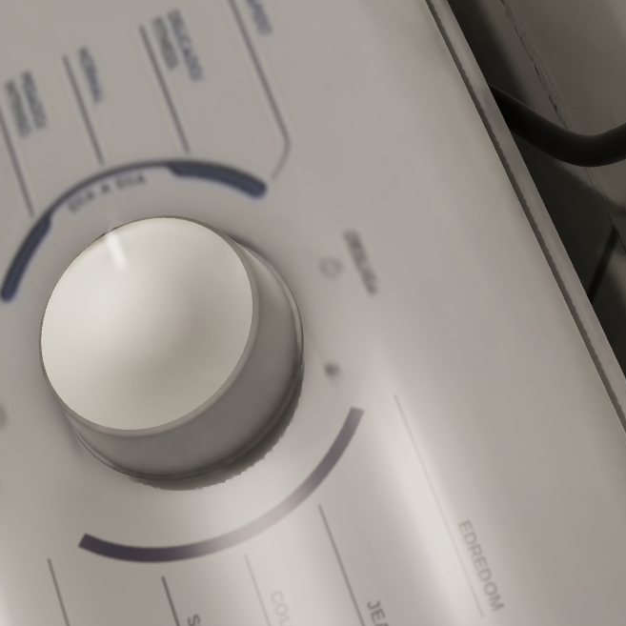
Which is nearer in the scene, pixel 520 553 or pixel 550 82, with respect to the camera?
pixel 520 553

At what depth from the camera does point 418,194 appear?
0.458 m

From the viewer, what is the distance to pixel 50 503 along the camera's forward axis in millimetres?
451

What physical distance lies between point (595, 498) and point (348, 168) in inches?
3.96

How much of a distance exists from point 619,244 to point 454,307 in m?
0.136

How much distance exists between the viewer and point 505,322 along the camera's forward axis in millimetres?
442

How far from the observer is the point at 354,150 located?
0.466 metres

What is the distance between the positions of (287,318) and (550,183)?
0.184 metres

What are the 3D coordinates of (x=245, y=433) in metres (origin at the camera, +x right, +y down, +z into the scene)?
(-0.015, 0.027, 0.439)

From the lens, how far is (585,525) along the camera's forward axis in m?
0.417

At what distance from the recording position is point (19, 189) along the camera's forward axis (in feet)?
1.606

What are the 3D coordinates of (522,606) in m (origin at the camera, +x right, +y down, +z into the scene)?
(0.044, 0.062, 0.410)

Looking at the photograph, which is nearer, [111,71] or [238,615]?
[238,615]

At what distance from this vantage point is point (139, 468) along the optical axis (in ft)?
1.458

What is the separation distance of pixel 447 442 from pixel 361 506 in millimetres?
23

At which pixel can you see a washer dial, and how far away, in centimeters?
(163, 376), 43.3 centimeters

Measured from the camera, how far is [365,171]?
0.463 meters

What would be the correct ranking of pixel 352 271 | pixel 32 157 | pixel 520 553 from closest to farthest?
pixel 520 553 < pixel 352 271 < pixel 32 157
